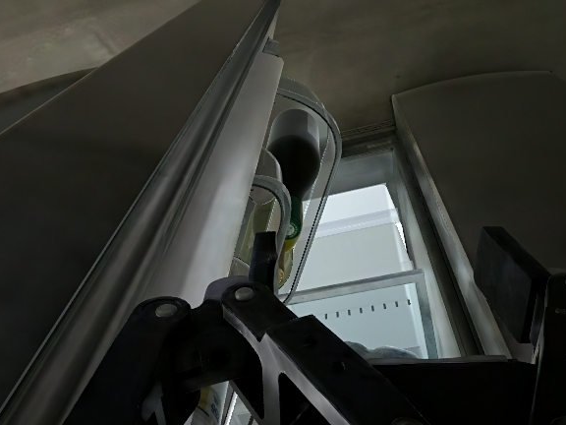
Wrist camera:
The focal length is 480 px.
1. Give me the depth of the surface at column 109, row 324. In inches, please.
8 inches.
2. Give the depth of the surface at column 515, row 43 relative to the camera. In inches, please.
49 inches.
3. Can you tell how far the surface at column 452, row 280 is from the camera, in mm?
766 millimeters.
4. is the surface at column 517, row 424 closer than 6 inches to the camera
Yes.
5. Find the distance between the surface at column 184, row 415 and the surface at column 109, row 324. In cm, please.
10 centimeters.
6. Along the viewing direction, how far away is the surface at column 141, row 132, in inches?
13 inches.
